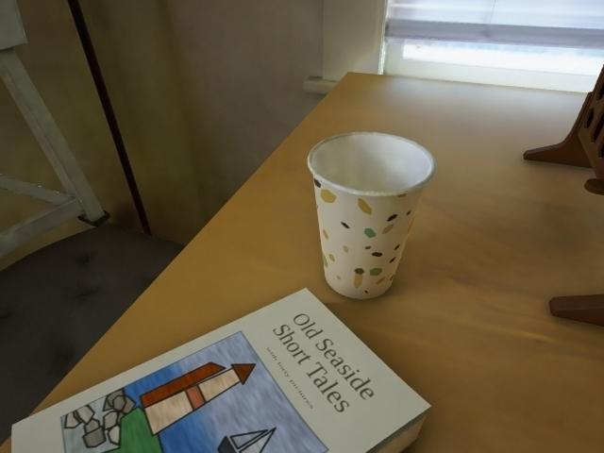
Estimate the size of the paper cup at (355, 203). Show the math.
Actual size: about 12.6 cm
Endpoints: (326, 279), (384, 133)
Apparent size = sqrt((384 - 326)^2 + (279 - 133)^2) = 157 px
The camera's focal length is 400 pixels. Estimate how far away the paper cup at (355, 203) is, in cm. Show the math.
Depth = focal length * actual size / apparent size = 400 * 12.6 / 157 = 32.1 cm
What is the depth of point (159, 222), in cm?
139.3
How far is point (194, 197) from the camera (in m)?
1.256
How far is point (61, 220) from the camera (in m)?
0.812
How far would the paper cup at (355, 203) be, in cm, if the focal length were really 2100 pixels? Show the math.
Depth = focal length * actual size / apparent size = 2100 * 12.6 / 157 = 168.5 cm
